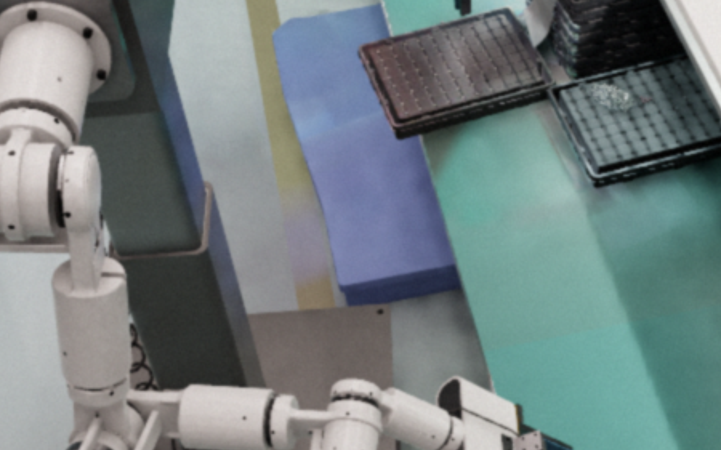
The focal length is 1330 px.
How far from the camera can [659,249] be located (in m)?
1.992

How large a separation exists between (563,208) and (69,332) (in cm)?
96.0

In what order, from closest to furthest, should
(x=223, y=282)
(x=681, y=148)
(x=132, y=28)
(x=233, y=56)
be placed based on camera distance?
(x=132, y=28)
(x=223, y=282)
(x=681, y=148)
(x=233, y=56)

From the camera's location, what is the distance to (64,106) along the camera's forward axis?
1310 millimetres

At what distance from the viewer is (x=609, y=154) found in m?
2.086

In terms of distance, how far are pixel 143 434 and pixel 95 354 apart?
0.148 m

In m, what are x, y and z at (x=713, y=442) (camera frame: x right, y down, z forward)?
(0.470, 0.290, 1.762)

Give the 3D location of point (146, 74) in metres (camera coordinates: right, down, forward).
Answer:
(-0.239, -0.168, 1.489)

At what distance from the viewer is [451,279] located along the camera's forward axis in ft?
9.341

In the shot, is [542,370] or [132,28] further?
[542,370]

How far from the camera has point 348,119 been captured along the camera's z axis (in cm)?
312.4

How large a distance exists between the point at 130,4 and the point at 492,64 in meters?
0.956

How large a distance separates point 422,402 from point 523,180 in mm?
696

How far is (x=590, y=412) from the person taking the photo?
5.949 feet

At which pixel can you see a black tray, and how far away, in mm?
(595, 130), 2125 mm

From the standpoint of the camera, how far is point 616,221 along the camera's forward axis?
2037 mm

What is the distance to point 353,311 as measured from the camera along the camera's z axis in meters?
2.491

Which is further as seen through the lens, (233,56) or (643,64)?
(233,56)
